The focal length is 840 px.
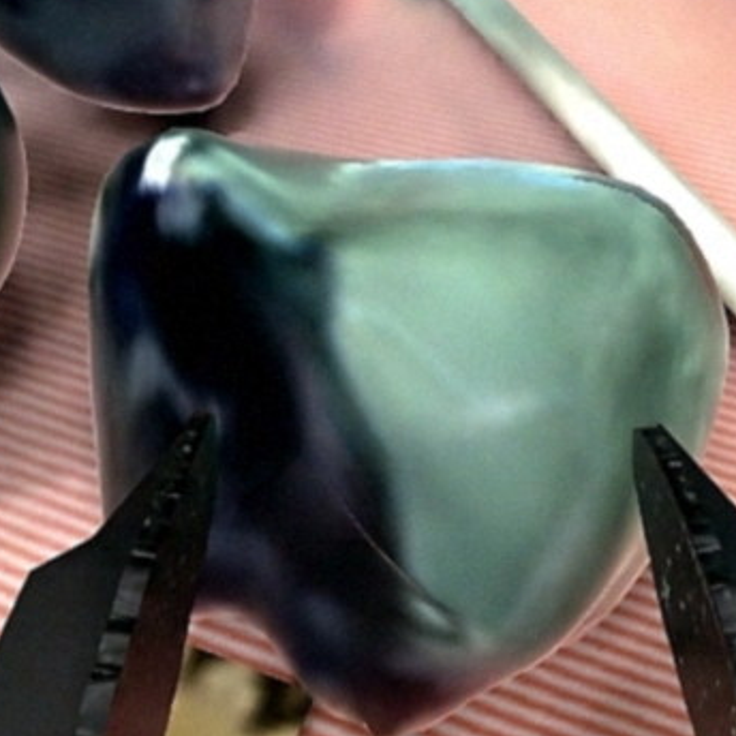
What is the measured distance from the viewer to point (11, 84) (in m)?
0.425

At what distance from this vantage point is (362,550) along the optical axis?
195 millimetres

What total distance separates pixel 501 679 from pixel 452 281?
0.312ft

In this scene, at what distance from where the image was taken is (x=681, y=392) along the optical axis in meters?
0.187

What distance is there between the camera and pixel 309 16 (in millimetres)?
455

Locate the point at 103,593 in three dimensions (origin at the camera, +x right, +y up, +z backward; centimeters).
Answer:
(-2.8, -2.4, -9.2)

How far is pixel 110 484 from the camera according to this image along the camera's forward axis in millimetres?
252

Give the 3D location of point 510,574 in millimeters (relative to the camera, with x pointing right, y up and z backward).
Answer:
(30, -42, -172)

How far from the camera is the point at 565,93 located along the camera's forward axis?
1.206ft

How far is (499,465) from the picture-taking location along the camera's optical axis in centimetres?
16.8

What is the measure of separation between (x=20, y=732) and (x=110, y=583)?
17mm

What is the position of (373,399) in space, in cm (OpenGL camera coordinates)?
(0.2, -0.7, -18.1)

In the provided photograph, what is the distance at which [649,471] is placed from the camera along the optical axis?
4.45 inches

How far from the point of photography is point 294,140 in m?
0.388
